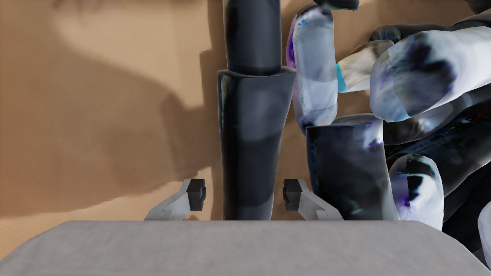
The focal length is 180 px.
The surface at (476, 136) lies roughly 23cm from the fingertips.
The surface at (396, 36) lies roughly 18cm from the fingertips.
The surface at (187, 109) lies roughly 7cm from the fingertips.
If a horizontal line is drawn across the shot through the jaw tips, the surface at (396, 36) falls above it.
